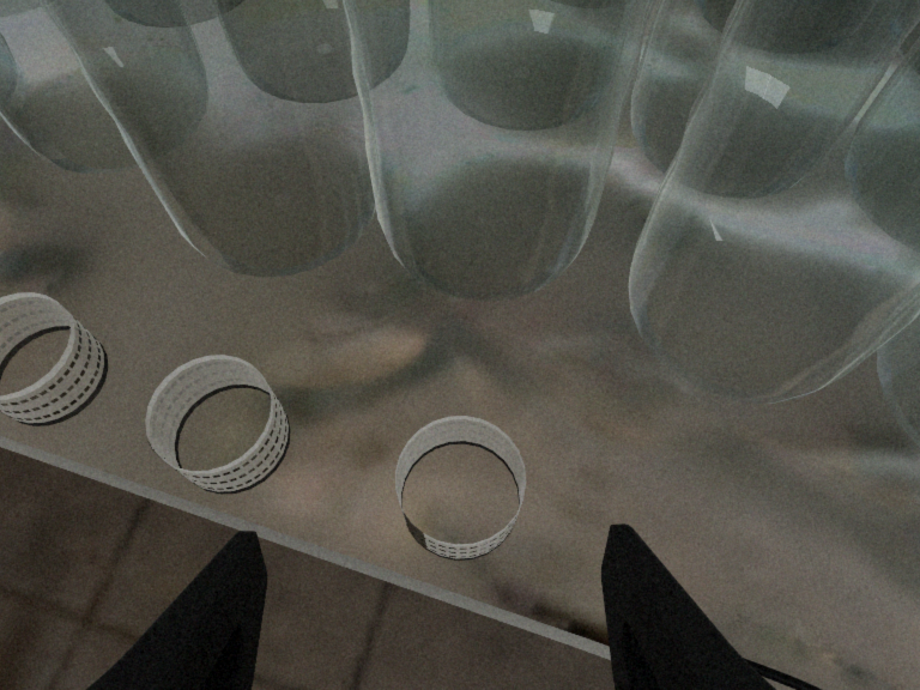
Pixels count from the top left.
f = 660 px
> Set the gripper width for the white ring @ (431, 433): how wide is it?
Approx. 3.4 cm
